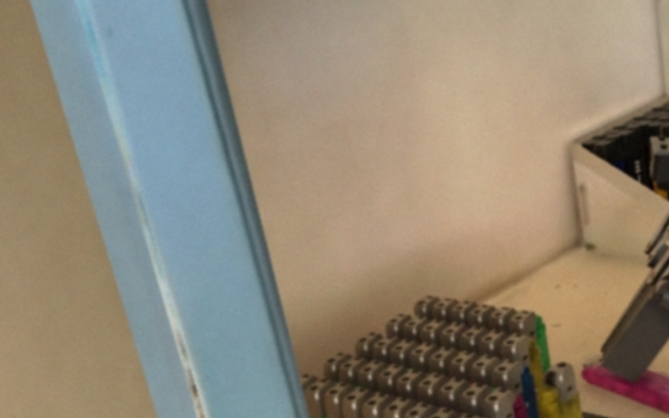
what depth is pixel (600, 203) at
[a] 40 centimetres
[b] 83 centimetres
b

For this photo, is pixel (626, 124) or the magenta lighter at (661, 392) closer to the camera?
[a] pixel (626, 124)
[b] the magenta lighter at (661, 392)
b

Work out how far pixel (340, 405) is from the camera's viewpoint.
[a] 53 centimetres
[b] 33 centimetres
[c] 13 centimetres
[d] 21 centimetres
a

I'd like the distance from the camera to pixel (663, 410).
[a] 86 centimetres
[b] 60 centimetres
b

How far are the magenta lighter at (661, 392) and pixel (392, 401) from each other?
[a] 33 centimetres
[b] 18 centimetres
b

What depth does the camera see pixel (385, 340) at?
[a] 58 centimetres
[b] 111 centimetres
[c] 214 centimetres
a

